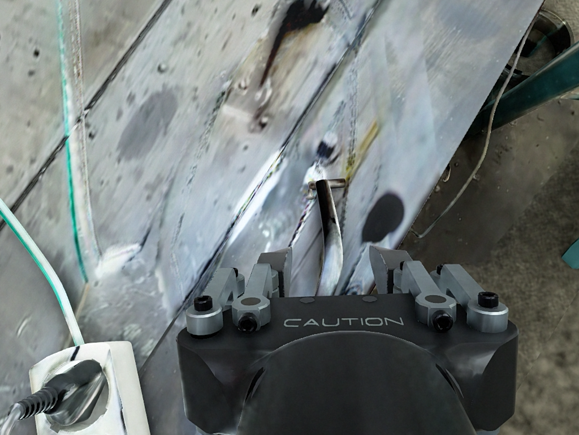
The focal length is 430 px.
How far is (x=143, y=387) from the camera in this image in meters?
0.27

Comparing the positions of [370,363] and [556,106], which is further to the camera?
[556,106]

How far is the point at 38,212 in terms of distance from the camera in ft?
0.97

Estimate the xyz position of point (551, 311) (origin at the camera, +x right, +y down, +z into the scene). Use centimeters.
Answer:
(50.0, 17.9, 82.8)

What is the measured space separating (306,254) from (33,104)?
22.7 cm

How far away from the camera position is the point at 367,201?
281 mm

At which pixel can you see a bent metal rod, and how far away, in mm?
(328, 220), 266 mm

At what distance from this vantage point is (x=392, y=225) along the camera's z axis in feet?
0.91

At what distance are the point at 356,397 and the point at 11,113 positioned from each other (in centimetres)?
34.2

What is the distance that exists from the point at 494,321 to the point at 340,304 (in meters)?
0.04

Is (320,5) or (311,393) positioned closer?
(311,393)

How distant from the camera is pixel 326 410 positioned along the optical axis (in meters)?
0.07

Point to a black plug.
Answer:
(67, 393)

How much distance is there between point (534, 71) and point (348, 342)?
1.04 m

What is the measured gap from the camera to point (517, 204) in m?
0.88

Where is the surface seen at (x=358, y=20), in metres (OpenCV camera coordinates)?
(0.049, -0.141, 0.312)

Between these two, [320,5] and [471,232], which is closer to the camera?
[320,5]

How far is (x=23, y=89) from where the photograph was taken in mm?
320

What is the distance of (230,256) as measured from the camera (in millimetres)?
280
